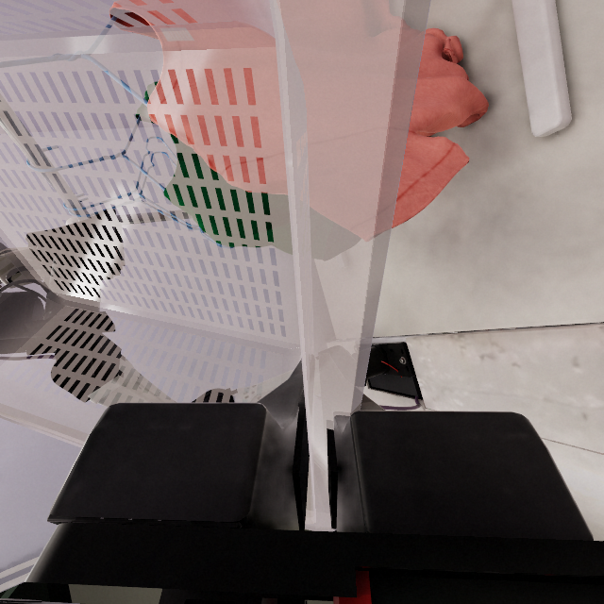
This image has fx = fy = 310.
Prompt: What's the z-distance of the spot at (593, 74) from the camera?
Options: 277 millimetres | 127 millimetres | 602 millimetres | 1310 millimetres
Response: 277 millimetres

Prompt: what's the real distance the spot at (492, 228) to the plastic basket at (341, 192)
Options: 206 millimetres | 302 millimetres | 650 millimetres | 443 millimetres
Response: 443 millimetres

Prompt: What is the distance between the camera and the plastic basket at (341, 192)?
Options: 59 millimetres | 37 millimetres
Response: 37 millimetres

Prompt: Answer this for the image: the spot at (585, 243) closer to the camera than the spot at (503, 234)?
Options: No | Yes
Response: Yes

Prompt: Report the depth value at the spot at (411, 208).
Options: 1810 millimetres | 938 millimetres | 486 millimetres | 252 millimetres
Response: 252 millimetres

